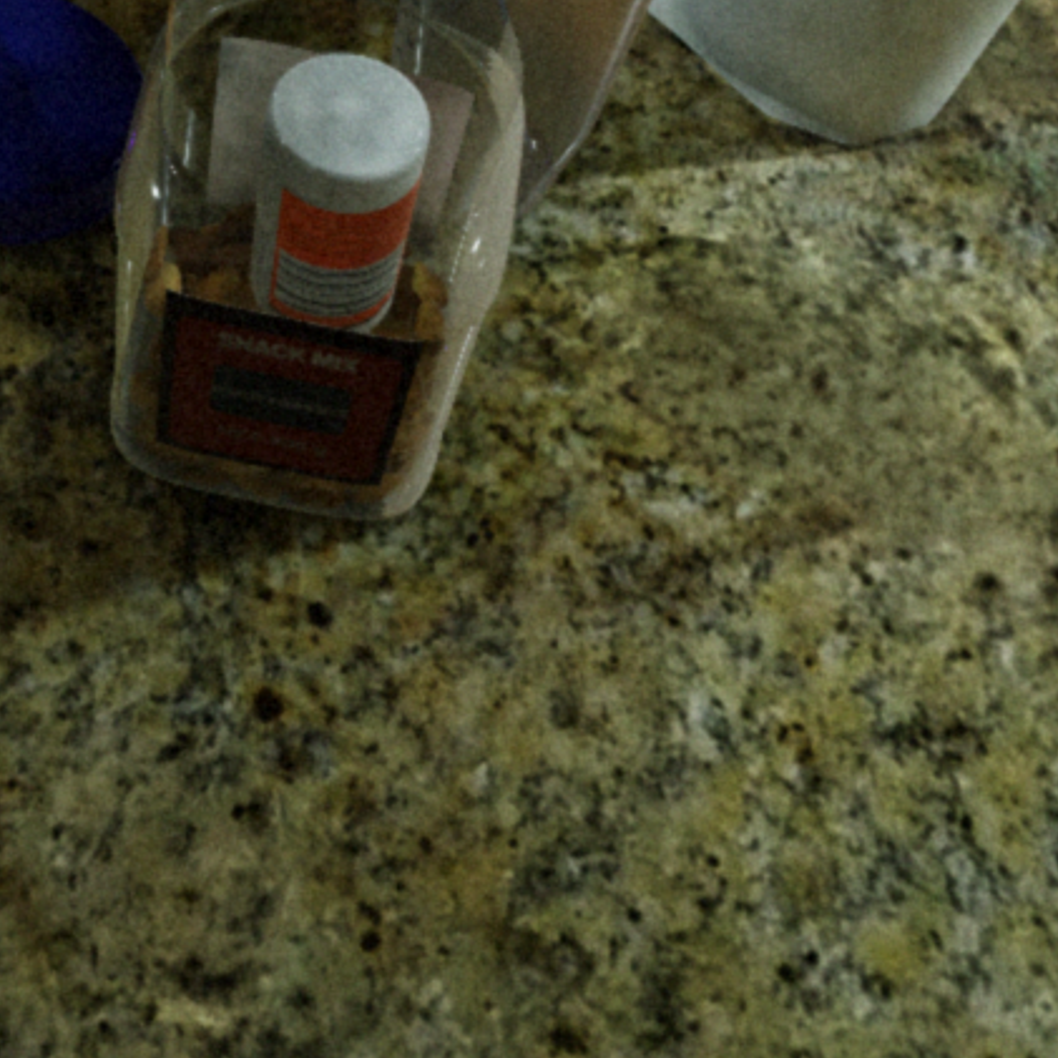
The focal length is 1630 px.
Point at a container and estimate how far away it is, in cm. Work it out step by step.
Pixel: (255, 378)
Opposite edges: (118, 173), (507, 251)
Span in the image = √((507 - 118)² + (251 - 173)²) = 397 px
Actual span ≈ 12.0 cm
Distance from the camera = focal length × actual span / span in the image = 1630 × 12.0 / 397 = 49.3 cm
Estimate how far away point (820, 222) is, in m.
0.70
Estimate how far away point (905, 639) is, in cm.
62.4
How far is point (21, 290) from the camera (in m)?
0.63
